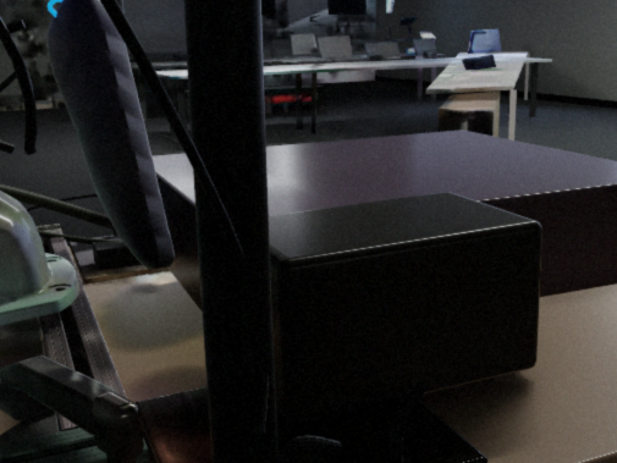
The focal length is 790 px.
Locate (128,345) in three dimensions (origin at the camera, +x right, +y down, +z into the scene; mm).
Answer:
(-138, 87, 603)

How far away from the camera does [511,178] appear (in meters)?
0.69

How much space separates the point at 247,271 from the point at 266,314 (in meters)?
0.03

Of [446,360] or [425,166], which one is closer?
[446,360]

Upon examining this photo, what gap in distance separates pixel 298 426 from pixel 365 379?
0.159 ft

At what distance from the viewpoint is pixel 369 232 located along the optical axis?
0.48m

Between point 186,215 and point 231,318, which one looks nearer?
point 231,318

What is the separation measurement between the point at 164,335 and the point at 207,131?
1.010ft

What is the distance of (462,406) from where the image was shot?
1.601ft

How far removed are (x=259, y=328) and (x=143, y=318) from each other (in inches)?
12.14

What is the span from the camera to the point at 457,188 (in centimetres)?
65.5

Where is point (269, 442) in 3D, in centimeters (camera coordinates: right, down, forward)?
(-1.9, 10.5, 39.1)

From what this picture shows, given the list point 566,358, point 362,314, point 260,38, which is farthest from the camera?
point 566,358

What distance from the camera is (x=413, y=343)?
475mm

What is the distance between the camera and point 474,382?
51.8 centimetres

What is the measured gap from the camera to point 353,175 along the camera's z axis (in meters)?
0.72

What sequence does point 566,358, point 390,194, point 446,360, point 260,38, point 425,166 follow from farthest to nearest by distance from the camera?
point 425,166, point 390,194, point 566,358, point 446,360, point 260,38

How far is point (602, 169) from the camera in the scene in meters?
0.72

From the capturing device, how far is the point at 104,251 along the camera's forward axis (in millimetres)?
762

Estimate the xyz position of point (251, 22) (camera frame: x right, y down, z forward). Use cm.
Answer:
(-2.5, -9.0, 34.0)

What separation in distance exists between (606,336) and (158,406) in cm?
32.7

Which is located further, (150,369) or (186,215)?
(186,215)

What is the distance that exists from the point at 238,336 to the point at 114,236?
0.56 meters
